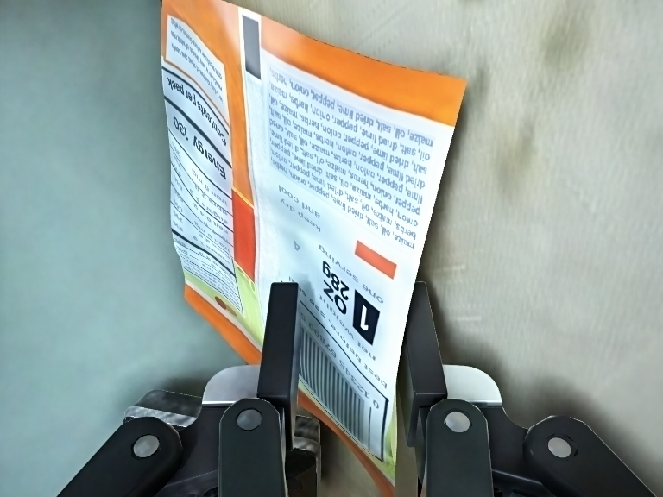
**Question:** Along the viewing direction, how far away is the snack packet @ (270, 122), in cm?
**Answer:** about 13.3 centimeters

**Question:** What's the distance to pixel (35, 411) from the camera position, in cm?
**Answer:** about 24.6 centimeters

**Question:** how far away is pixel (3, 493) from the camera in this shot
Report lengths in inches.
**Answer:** about 9.9 inches

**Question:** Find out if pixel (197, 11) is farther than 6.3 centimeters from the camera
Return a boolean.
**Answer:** true

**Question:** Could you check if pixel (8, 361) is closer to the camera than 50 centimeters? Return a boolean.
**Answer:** true

